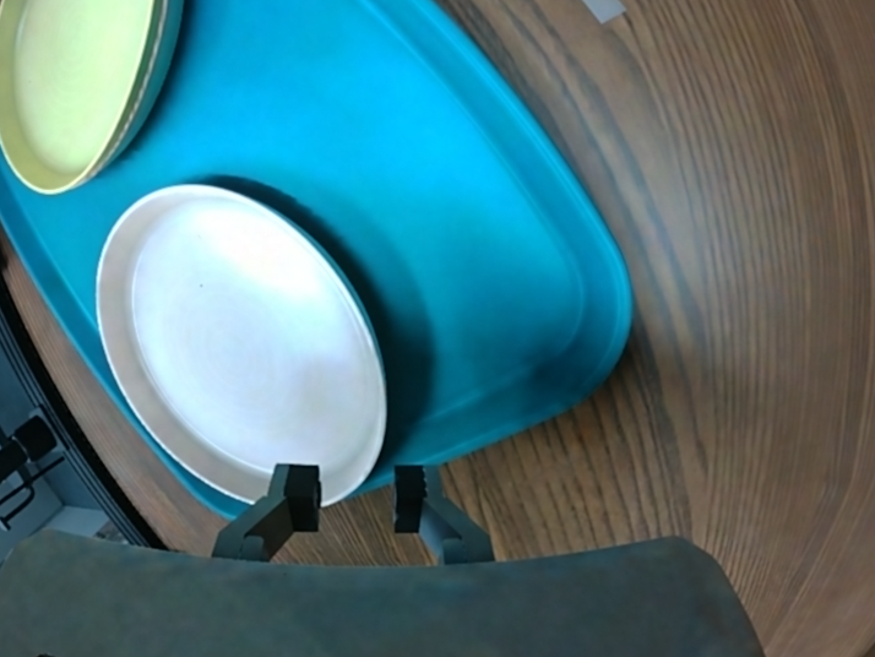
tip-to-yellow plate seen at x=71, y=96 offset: Left 0.17 meters; up 0.15 meters; forward 0.11 meters.
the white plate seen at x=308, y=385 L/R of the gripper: Left.
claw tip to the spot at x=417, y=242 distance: 0.09 meters.
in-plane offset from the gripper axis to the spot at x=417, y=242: Right 0.02 meters; up 0.07 meters.
